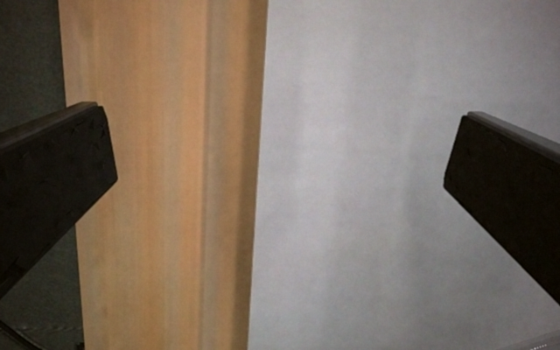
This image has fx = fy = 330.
Could you estimate how far the point at (203, 78) is from the camera in meters?
0.174 m
Let me know the depth of the point at (482, 158). Give it in meters.
0.078 m
Please tell me the depth of the point at (485, 161) as seen from the camera. Give it in meters.
0.077 m
Please tell me the depth of the point at (402, 80) as seen from the camera. Give it in meters.
0.164 m
Say whether the point at (269, 294) is located less than 0.3 m from the camera that shot this. True or false?
true
Does the camera see the point at (146, 324) from a shorter distance than the point at (84, 29)? True or false?
false
What's the straight distance from the point at (146, 324) over to the point at (84, 29) in meters?
0.174 m
